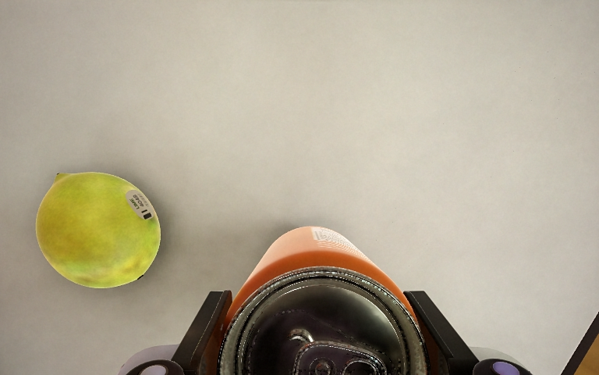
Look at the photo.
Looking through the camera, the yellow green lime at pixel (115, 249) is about 15.8 centimeters away.
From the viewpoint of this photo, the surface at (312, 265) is 8.9 centimeters away.
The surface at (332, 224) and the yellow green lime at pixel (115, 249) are 11.7 centimeters apart.
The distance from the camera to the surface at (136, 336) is 20.3 centimeters.
